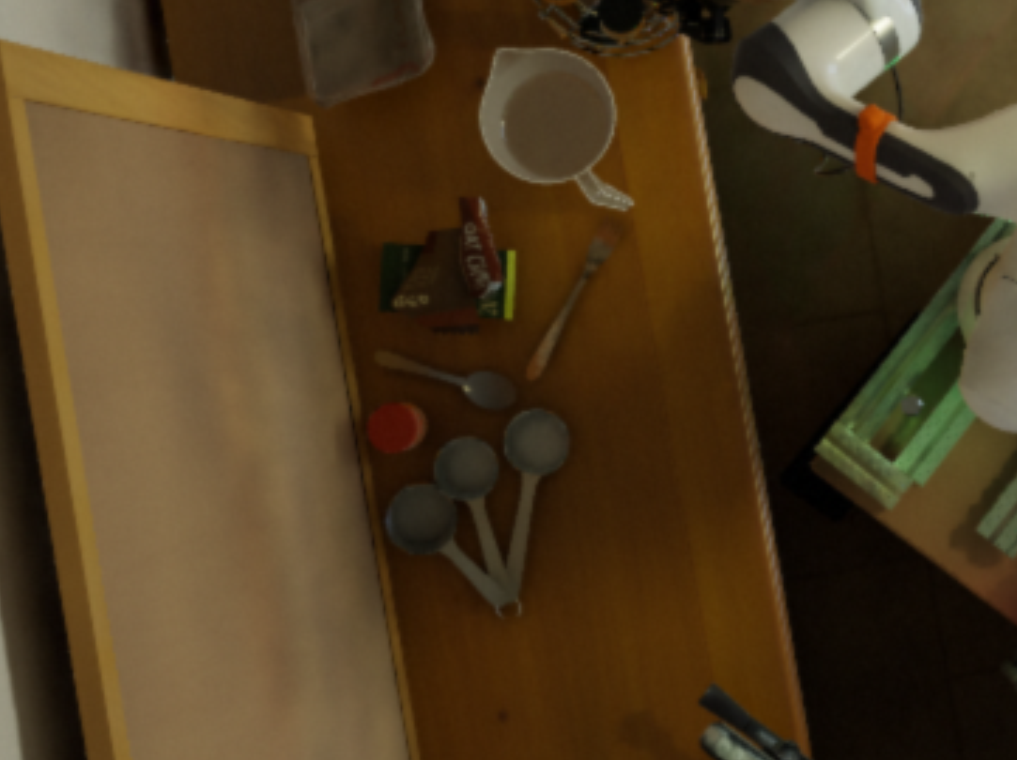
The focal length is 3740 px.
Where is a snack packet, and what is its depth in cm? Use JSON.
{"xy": [446, 266], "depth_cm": 363.4}
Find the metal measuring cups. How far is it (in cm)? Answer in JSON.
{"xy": [474, 477], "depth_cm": 371.3}
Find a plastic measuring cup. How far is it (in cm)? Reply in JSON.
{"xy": [559, 139], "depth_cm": 375.1}
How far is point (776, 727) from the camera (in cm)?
370.7
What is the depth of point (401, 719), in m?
3.641
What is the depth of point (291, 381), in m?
3.431
